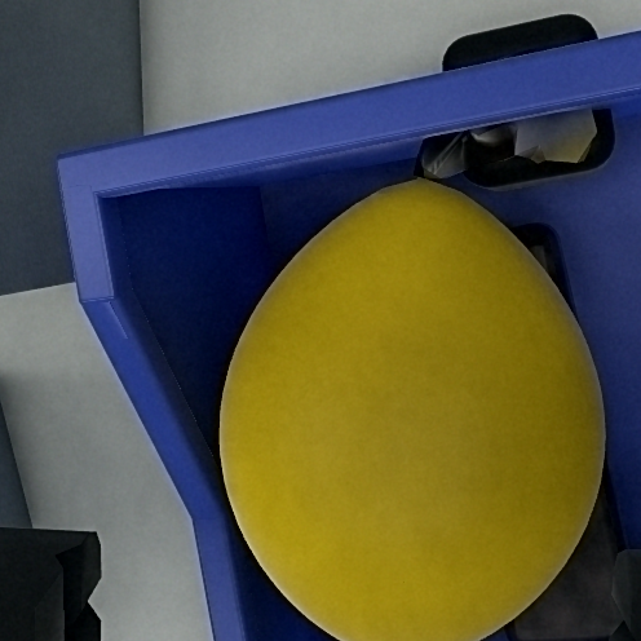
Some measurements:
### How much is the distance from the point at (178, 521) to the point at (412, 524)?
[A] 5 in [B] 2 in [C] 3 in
[A] 5 in

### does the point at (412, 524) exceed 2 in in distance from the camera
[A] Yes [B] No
[A] Yes

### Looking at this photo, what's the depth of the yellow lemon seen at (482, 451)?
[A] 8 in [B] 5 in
[B] 5 in

